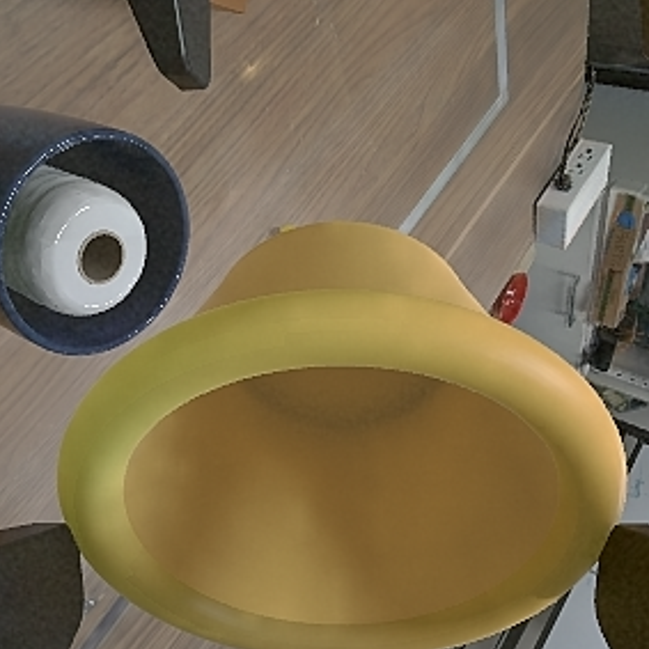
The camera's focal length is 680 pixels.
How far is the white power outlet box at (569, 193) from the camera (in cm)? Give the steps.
Physical span ≈ 15.6 cm
Edge pixels: (539, 242), (602, 142)
Span in the image = √((602 - 539)² + (242 - 142)²) = 118 px
Depth = focal length × physical span / span in the image = 680 × 15.6 / 118 = 89.9 cm
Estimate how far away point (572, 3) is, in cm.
76.9
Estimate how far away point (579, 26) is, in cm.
80.9
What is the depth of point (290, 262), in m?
0.067
